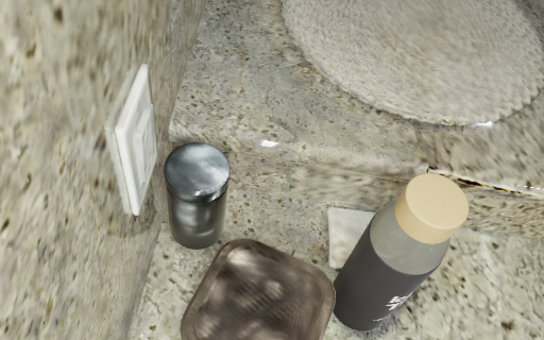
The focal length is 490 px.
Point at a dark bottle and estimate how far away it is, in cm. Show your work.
Location: (367, 273)
Edges: (353, 249), (412, 292)
Size in pixels = sqrt((412 - 353)**2 + (292 - 249)**2) = 73 px
Physical size ~ 6.5 cm
Depth = focal length * physical size / size in pixels = 490 * 6.5 / 73 = 43.6 cm
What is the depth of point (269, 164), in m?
0.58
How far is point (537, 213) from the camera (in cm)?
59.9
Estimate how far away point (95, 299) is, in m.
0.36
